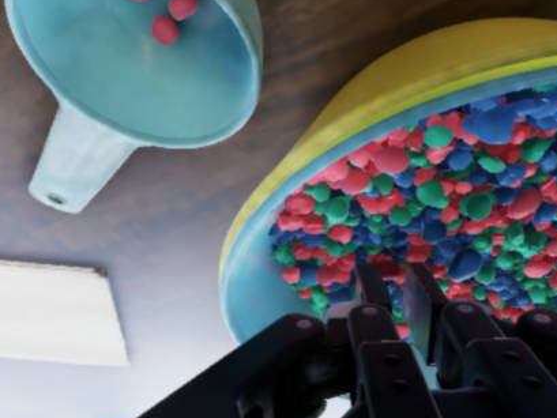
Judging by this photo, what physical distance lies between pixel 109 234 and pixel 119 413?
288 mm

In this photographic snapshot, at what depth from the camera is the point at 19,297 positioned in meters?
0.273

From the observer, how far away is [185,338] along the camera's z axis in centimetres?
31.8

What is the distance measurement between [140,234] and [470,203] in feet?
0.522

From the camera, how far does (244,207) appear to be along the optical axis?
0.115 meters

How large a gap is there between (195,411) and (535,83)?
0.279ft

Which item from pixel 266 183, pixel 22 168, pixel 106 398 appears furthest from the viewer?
pixel 106 398

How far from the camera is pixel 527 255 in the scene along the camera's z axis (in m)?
0.155

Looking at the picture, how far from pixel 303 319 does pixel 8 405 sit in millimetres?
426

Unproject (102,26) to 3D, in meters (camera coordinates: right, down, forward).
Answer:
(-0.051, -0.053, 0.147)

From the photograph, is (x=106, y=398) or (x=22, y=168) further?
(x=106, y=398)

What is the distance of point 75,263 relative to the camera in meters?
0.253

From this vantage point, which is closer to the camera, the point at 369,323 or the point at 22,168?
the point at 369,323

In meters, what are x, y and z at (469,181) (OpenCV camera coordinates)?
(0.056, -0.008, 0.133)

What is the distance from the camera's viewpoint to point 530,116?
0.388 feet

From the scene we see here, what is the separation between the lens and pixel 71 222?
227 mm

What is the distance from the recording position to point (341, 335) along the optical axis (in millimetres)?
121
